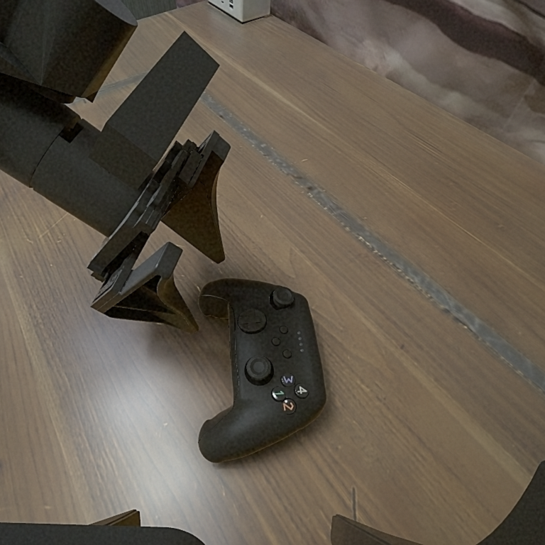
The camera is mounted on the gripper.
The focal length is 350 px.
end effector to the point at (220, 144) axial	0.160 m
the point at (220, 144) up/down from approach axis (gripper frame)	0.153 m up
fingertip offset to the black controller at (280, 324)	0.034 m right, 0.013 m up and 0.163 m forward
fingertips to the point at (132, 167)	0.153 m
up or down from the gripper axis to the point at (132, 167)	up
